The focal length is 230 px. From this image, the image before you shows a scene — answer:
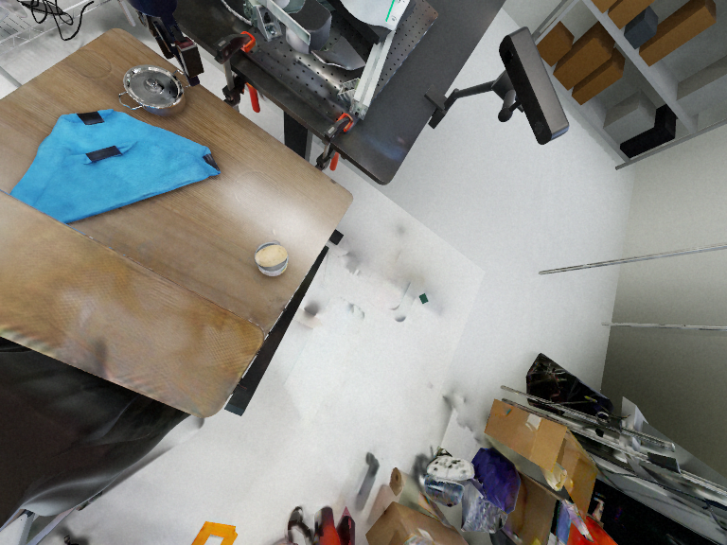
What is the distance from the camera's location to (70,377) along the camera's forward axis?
506mm

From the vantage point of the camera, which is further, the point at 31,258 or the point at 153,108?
the point at 153,108

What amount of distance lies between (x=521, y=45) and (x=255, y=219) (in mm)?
567

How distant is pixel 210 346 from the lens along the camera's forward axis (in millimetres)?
356

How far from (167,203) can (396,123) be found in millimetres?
583

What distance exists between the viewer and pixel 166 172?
0.48m

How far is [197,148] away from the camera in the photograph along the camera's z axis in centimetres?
50.7

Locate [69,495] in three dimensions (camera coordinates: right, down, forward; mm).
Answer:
(-505, 383, 391)

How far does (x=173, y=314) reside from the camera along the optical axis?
346mm

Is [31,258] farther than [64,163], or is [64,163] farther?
[64,163]

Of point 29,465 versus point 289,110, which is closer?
point 29,465

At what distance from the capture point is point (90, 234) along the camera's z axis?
0.43m

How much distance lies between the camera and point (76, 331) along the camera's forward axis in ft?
1.01

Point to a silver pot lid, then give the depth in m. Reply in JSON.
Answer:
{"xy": [144, 91], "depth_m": 0.464}

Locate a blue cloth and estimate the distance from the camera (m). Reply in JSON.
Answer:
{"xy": [86, 166], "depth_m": 0.434}

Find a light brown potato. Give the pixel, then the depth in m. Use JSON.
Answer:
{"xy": [278, 251], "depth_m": 0.458}

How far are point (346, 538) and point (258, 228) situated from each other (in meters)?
1.34

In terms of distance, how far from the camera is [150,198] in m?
0.47

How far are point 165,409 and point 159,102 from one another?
0.75 m

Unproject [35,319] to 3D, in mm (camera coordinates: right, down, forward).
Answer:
(-429, 61, 298)
